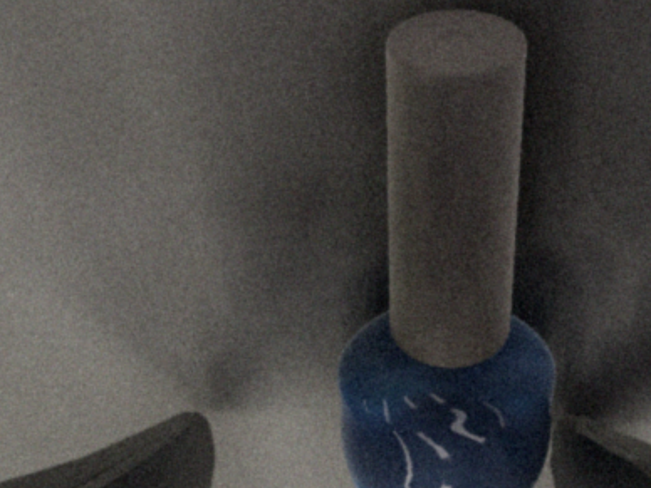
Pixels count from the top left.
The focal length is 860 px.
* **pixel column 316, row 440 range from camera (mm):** 158
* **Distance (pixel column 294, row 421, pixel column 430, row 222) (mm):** 70
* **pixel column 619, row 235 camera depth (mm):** 118
